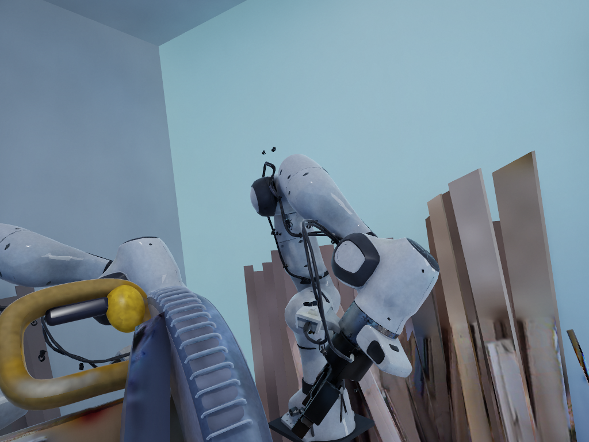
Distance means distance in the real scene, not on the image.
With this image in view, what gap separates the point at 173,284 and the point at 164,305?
335 millimetres

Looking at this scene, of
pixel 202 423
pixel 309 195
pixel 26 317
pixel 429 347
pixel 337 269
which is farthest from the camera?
pixel 429 347

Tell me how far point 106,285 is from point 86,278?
1.556 feet

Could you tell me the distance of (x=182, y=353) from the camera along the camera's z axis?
328 millimetres

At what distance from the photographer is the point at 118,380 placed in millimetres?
367

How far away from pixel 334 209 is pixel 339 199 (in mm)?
23

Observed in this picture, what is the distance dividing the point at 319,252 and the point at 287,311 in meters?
0.187

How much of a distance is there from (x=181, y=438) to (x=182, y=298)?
0.414ft

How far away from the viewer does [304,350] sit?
104.1 cm

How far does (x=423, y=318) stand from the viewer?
187.5 cm

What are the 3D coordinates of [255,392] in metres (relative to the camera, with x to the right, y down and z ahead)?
(-0.033, 0.144, 0.330)

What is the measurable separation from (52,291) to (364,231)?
1.872 feet

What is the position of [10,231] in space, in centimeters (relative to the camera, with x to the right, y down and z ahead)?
(-57.1, 2.1, 79.0)

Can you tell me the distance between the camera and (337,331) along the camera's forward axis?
2.031ft

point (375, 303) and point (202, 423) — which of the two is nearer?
point (202, 423)

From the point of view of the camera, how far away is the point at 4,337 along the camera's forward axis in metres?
0.350

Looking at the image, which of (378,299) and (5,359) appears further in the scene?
(378,299)

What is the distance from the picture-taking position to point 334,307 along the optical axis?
1.076 m

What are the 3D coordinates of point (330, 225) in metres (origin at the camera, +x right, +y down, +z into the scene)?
(0.077, 0.010, 0.837)

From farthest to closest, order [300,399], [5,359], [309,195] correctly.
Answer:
[300,399]
[309,195]
[5,359]

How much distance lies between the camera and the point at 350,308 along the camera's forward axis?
62.5 centimetres

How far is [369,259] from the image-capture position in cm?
62.0

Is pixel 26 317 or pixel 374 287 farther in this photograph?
pixel 374 287
